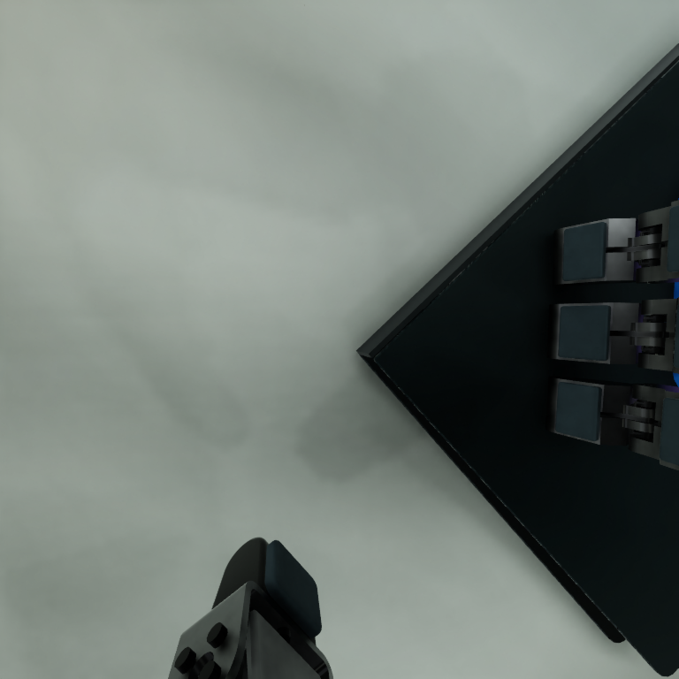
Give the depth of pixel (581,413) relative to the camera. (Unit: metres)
0.150 m.
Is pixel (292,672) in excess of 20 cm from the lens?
No.
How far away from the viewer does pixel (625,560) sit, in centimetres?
18.4 cm.
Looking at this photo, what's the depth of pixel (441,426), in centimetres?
15.9 cm.
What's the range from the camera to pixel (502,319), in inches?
6.4 in.
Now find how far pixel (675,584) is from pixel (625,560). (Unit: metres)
0.038 m.
